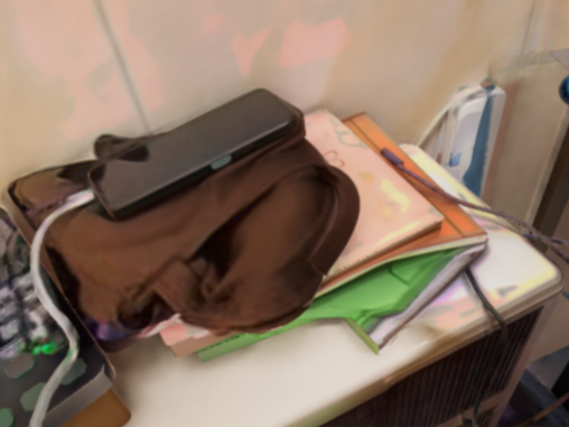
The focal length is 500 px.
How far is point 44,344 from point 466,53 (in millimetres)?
471

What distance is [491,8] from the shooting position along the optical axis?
49.9 centimetres

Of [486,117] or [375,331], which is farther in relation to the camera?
[486,117]

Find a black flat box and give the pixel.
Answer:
(201,148)

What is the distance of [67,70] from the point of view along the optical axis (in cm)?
38.0

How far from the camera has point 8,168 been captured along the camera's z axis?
412mm

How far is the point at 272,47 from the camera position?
0.435 meters

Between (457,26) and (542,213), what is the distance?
11.16 inches

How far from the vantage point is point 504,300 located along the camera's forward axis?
41.0cm

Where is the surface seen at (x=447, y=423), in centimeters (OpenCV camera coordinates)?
(17.1, 22.0, 52.3)

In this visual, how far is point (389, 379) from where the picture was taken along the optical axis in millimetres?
382

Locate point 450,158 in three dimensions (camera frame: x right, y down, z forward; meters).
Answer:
(0.193, -0.063, 0.591)

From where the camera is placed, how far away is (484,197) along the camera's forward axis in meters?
0.708

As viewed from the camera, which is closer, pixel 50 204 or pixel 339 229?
pixel 339 229

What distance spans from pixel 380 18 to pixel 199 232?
0.260m

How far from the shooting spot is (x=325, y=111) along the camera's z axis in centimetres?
50.1

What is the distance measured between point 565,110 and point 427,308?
0.935 feet

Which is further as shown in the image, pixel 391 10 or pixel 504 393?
pixel 504 393
